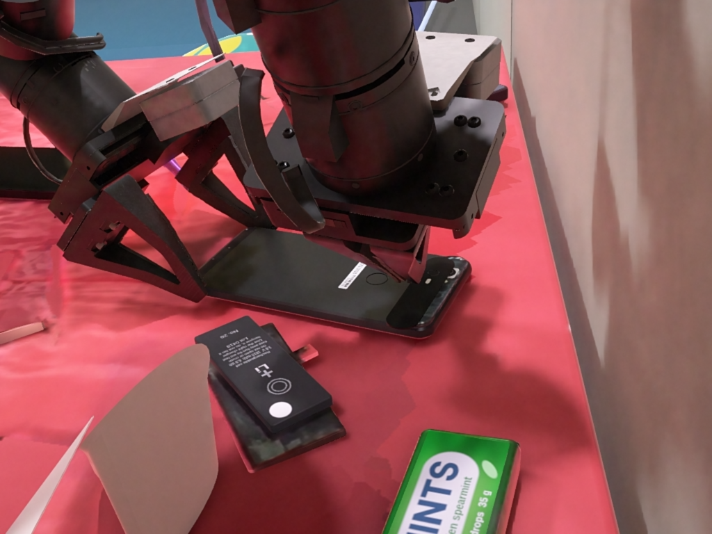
the black phone battery at pixel [249, 368] vs the spot at [363, 139], which is further away
Return JSON.
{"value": "black phone battery at pixel [249, 368]"}
How far is the spot at [169, 259] from where the picture was taken in m? Round it. Return JSON.
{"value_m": 0.44}
Camera distance of the spot at [669, 348] in m? Round it. Return JSON.
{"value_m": 0.28}
Is the spot at [694, 405] located more distant from the camera compared to the spot at [560, 146]? Return JSON.
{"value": false}
If I'm looking through this camera, how far away is the spot at [334, 98] in m? Round it. Return JSON.
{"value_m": 0.28}
distance camera the spot at [420, 526]
In m, please. Round it. Return JSON.
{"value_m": 0.28}
